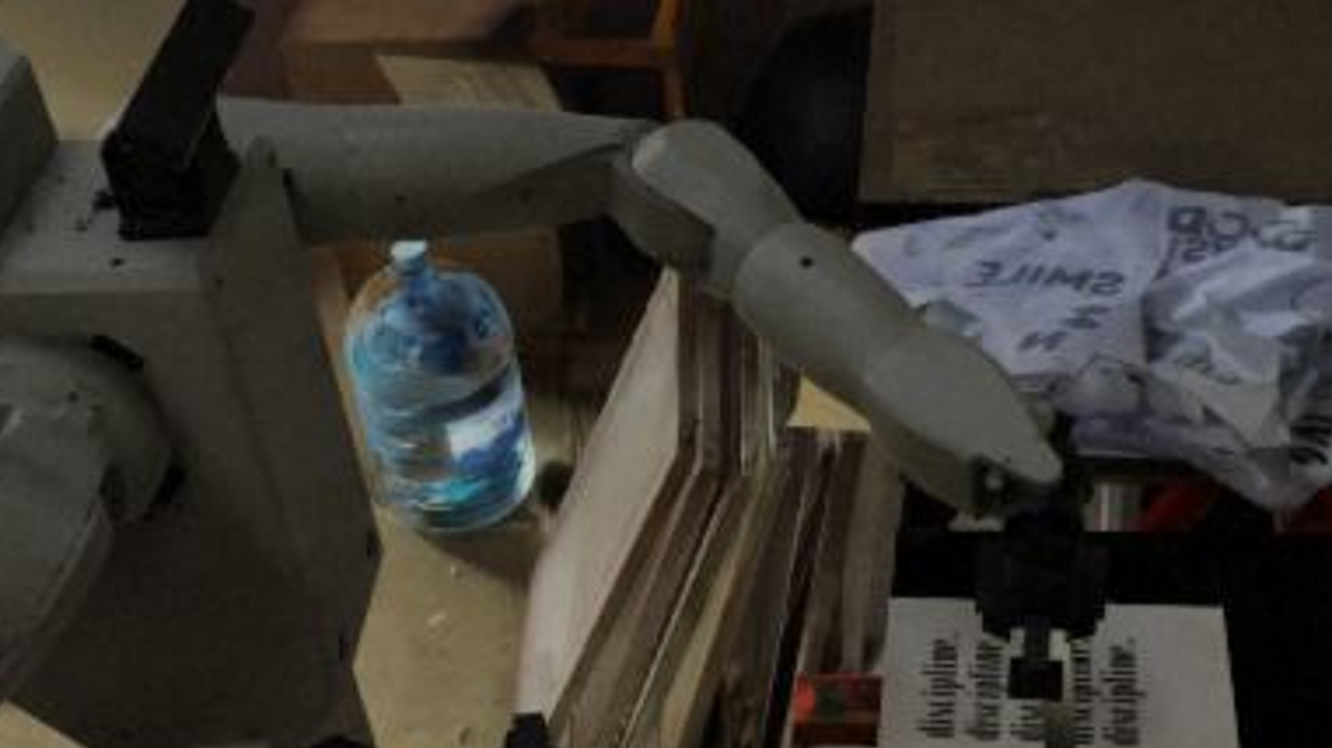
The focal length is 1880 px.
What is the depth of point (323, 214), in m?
1.533
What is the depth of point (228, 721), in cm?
153.0
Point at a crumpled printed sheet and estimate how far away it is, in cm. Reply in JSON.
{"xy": [1295, 288], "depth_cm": 193.3}
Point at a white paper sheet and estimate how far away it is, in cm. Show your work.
Position in the image: (1183, 728)
Endpoints: (1073, 705), (1233, 695)
Apparent size = sqrt((1233 - 1073)^2 + (705 - 695)^2) = 160 px
True size: about 13.5 cm
Depth = focal length * true size / apparent size = 1880 * 13.5 / 160 = 158.6 cm
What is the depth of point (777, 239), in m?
1.516
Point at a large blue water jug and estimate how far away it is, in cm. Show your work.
Position in the image: (459, 407)
Endpoints: (356, 404), (517, 364)
Apparent size = sqrt((517 - 356)^2 + (404 - 364)^2) = 166 px
True size: about 26.2 cm
Depth = focal length * true size / apparent size = 1880 * 26.2 / 166 = 296.7 cm
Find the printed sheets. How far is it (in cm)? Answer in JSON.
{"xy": [1242, 386], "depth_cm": 180.2}
